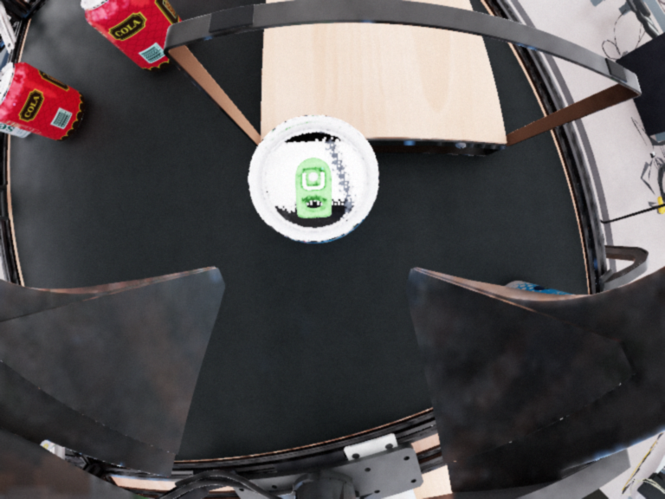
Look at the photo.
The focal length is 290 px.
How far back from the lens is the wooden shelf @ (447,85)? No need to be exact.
20 cm
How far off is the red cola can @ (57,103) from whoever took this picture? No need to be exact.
19 cm
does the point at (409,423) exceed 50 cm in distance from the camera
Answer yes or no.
No
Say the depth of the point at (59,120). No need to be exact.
20 cm
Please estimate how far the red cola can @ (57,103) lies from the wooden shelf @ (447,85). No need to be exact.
39 cm
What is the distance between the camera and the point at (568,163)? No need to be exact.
24 cm
